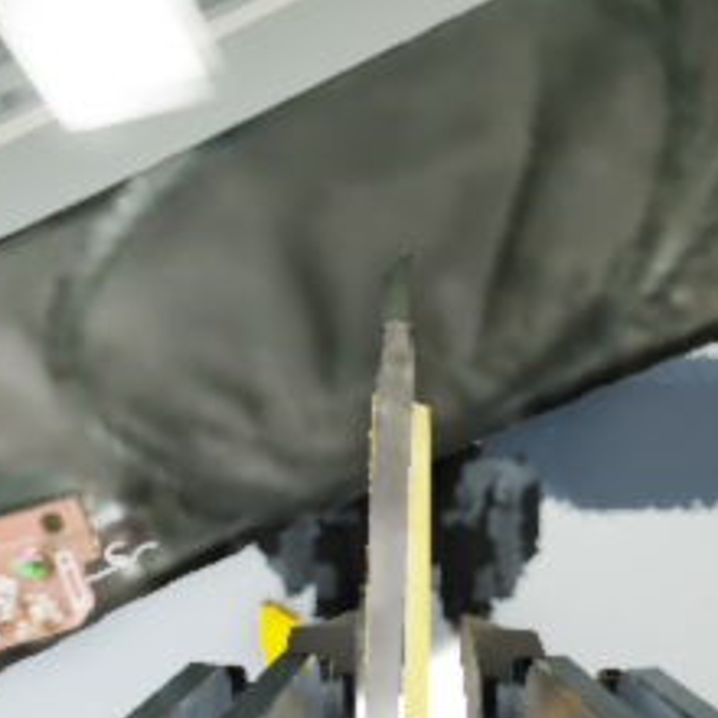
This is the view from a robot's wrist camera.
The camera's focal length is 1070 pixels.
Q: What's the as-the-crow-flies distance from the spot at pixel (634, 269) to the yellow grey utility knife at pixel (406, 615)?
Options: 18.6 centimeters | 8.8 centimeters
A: 8.8 centimeters
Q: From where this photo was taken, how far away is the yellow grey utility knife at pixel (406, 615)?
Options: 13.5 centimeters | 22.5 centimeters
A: 22.5 centimeters
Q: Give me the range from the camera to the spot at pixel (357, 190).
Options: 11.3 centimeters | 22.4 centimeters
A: 22.4 centimeters
